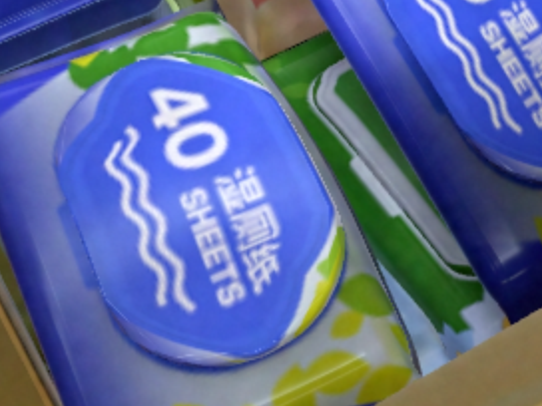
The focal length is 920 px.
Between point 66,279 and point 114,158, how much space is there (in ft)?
0.138

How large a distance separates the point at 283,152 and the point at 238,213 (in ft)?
0.089

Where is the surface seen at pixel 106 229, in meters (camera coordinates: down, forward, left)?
(0.008, 0.282, 0.049)

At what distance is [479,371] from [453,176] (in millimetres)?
228

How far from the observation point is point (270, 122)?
0.305 meters

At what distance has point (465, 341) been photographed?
33.8cm

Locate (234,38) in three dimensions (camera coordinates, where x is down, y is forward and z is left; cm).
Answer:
(-5.9, 33.1, 1.3)

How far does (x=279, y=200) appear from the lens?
0.291 m

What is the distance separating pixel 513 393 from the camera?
75 millimetres

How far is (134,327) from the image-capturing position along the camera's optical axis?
26.8cm

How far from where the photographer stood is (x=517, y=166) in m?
0.316

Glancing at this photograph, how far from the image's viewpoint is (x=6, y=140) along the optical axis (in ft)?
0.977

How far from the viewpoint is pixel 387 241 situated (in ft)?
1.174

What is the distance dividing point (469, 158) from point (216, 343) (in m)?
0.115

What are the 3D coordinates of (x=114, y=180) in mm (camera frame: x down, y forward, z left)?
(-7, 290, 48)

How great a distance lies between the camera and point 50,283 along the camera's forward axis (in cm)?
27.5
